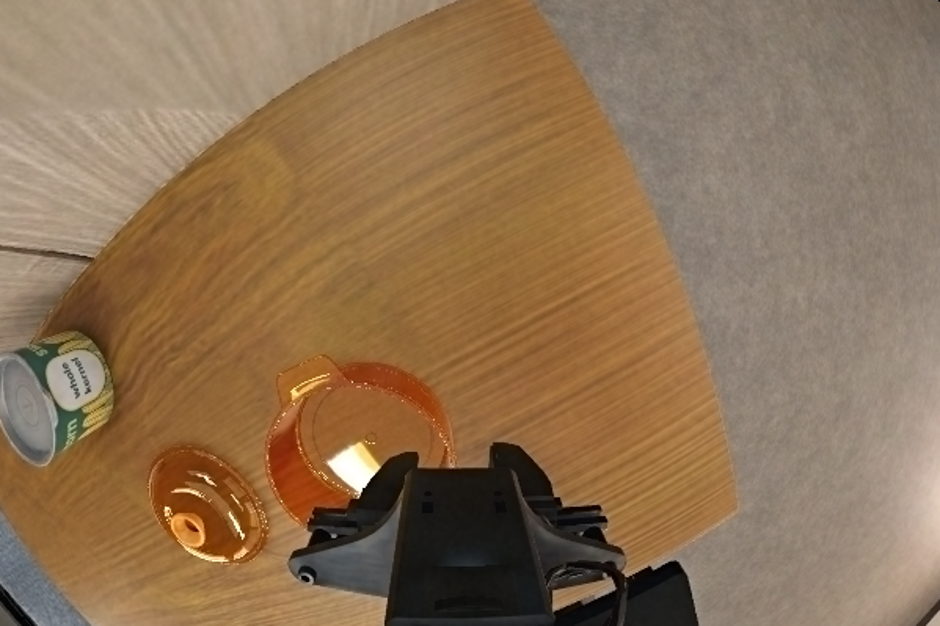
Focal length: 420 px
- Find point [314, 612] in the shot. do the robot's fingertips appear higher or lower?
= higher
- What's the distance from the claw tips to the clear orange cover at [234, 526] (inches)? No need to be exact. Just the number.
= 5
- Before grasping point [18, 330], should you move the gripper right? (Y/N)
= N
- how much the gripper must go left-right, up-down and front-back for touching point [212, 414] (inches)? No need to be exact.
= left: 5, up: 0 and forward: 1
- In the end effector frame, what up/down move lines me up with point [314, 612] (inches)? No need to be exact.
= down: 6
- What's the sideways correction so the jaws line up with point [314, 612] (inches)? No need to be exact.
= left: 4
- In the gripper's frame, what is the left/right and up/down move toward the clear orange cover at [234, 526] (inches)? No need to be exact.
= left: 5 and down: 2
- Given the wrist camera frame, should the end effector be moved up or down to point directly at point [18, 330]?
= up
